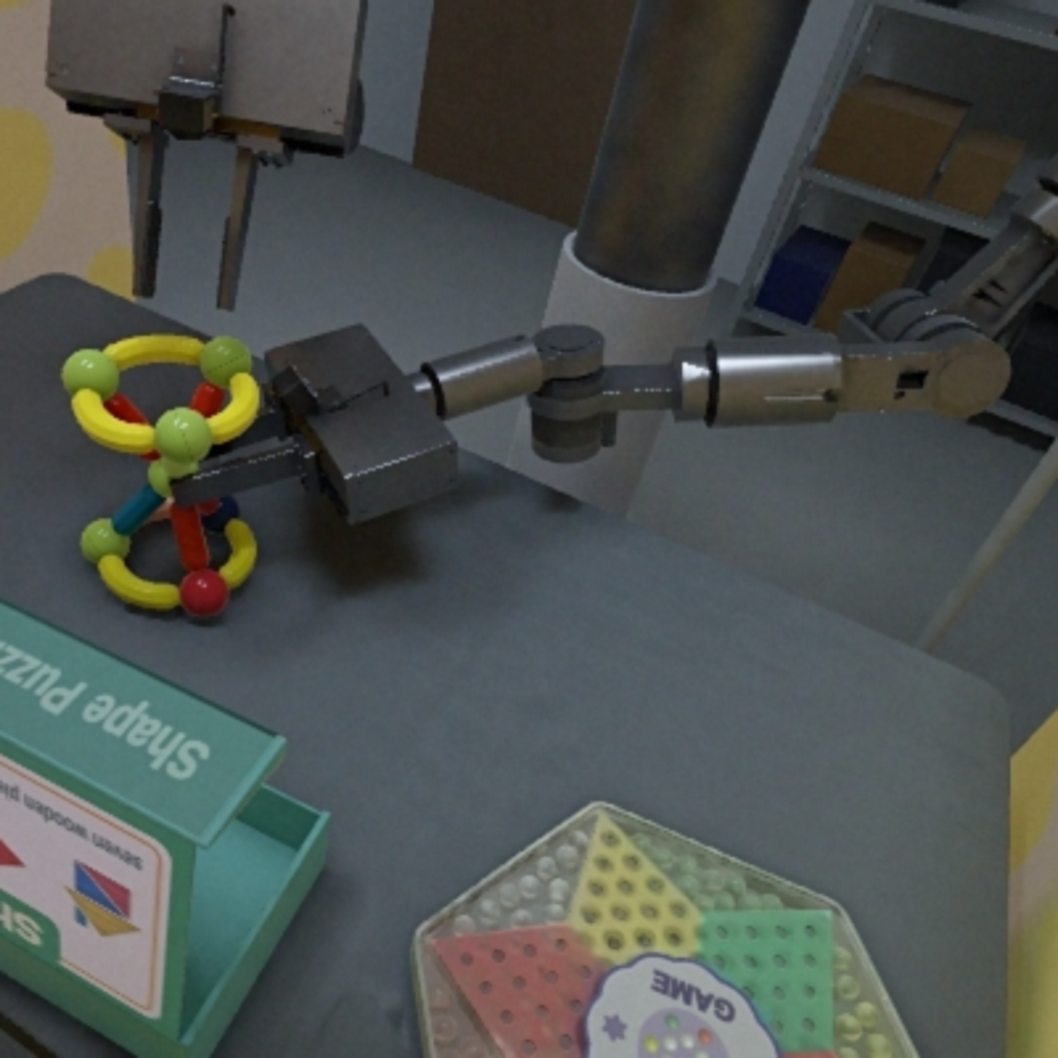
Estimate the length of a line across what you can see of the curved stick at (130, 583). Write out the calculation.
Real size ≈ 6.4 cm
Edge pixels: (97, 567), (174, 605)
Size in pixels = sqrt((174 - 97)^2 + (605 - 567)^2) = 86 px
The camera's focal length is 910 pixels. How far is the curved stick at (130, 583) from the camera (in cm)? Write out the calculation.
Depth = focal length * real size / size in pixels = 910 * 6.4 / 86 = 67.7 cm
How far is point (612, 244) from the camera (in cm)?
86.5
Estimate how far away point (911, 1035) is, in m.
0.50
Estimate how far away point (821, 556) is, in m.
2.05
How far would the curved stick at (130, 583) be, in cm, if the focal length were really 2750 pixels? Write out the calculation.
Depth = focal length * real size / size in pixels = 2750 * 6.4 / 86 = 204.7 cm
